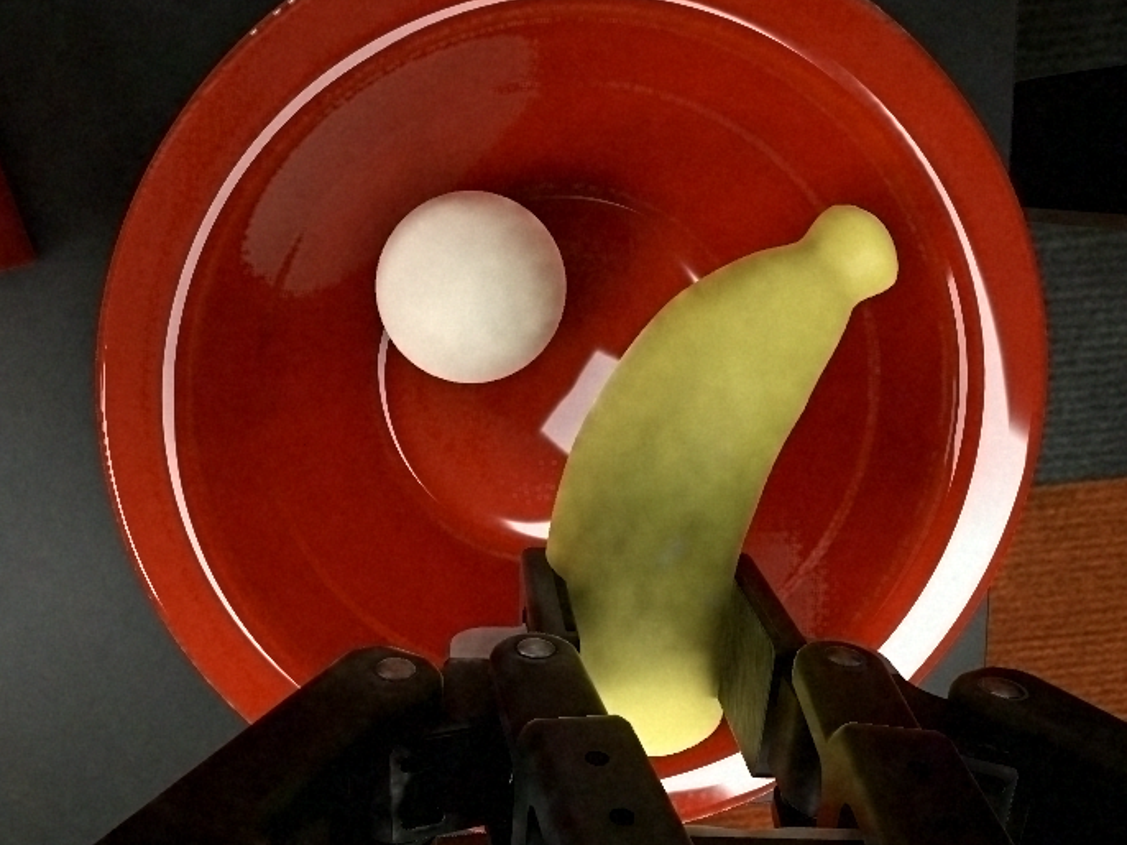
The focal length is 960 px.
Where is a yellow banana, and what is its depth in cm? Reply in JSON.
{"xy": [682, 505], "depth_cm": 14.2}
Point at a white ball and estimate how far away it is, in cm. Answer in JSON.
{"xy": [492, 283], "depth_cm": 18.2}
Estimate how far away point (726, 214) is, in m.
0.207
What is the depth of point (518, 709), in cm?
11.1
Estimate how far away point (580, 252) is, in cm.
22.0
